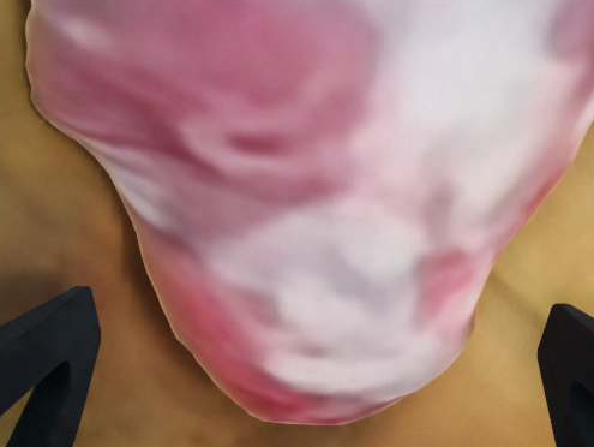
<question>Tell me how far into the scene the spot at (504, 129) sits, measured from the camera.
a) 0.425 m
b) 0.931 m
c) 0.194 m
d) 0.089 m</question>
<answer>d</answer>
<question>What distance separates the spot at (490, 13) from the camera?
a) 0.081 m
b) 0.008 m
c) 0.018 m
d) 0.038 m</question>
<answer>a</answer>
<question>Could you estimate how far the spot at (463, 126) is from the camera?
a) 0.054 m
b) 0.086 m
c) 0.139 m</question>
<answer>b</answer>
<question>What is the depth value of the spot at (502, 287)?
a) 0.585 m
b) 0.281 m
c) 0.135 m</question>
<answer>c</answer>
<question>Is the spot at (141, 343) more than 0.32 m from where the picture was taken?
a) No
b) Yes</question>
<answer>a</answer>
